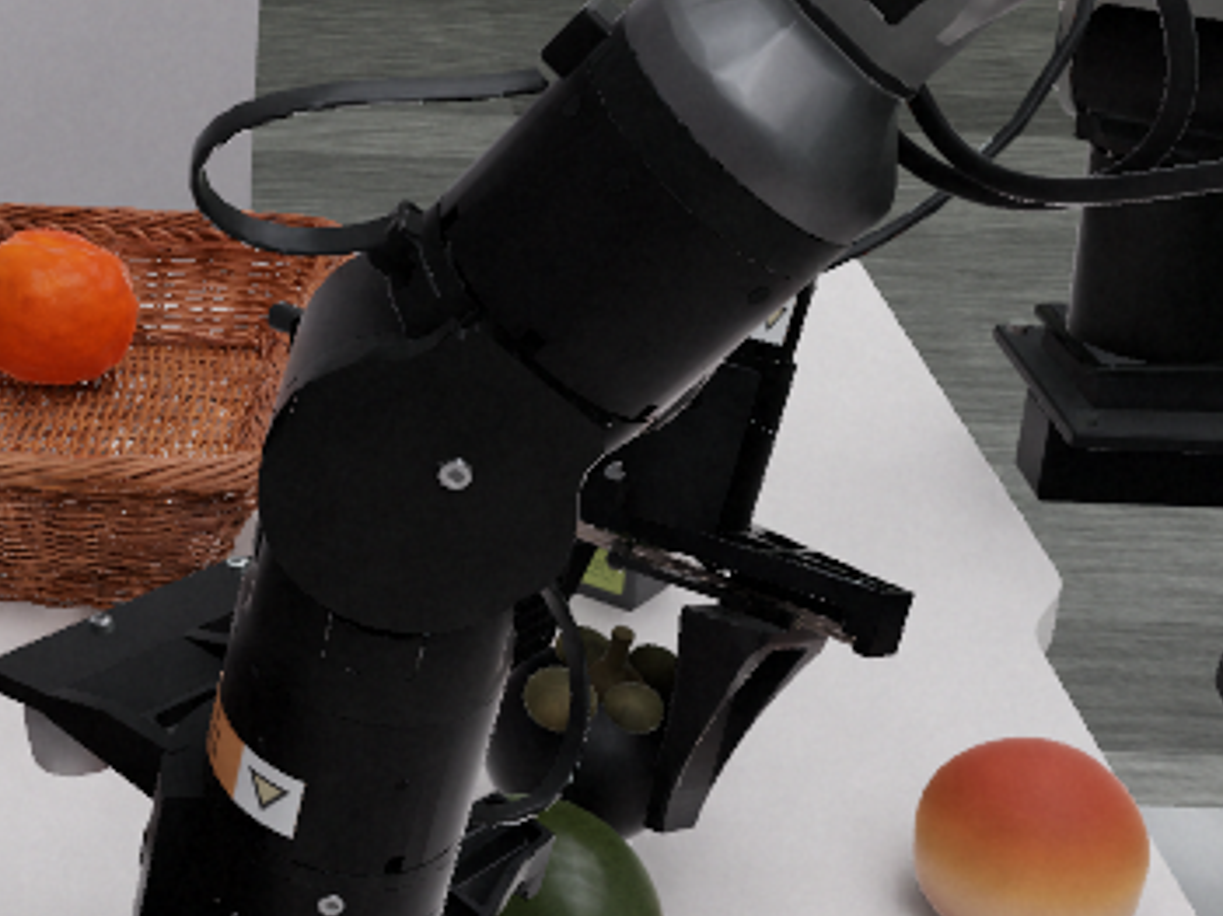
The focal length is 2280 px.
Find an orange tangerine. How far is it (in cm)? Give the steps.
Position in the image: (61, 309)
Endpoints: (55, 231), (55, 384)
Size in pixels = 384 − 231 = 153 px
Actual size ≈ 6.8 cm
Depth = focal length × actual size ÷ size in pixels = 2280 × 6.8 ÷ 153 = 101.3 cm
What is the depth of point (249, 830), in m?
0.46
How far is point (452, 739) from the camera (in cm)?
44.7
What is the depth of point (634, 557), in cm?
67.3
